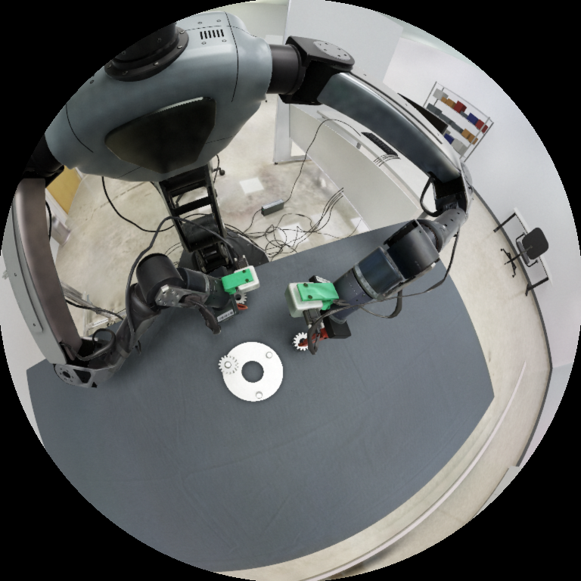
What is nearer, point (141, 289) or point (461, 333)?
point (141, 289)

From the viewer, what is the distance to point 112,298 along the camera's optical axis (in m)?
1.244

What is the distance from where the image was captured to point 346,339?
1.594 feet

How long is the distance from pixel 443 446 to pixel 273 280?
78.4 cm

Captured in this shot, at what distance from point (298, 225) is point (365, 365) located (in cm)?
148.2

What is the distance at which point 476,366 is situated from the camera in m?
0.500

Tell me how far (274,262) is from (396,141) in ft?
1.356

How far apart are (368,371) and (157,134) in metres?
0.633

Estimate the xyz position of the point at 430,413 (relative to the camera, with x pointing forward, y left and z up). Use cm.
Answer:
(42.6, -42.6, -37.3)

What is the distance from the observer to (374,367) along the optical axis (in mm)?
466

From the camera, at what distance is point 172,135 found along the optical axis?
0.629 feet

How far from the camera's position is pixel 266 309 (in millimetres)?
488

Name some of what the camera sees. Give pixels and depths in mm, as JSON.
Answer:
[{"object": "silver plate", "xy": [268, 383], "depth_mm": 416}]

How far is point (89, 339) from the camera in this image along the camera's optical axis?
24.9cm

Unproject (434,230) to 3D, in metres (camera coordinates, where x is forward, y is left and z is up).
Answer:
(0.220, -0.199, 0.083)

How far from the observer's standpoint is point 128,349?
0.789 ft

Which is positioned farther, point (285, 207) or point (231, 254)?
point (285, 207)

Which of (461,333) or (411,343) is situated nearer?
(411,343)
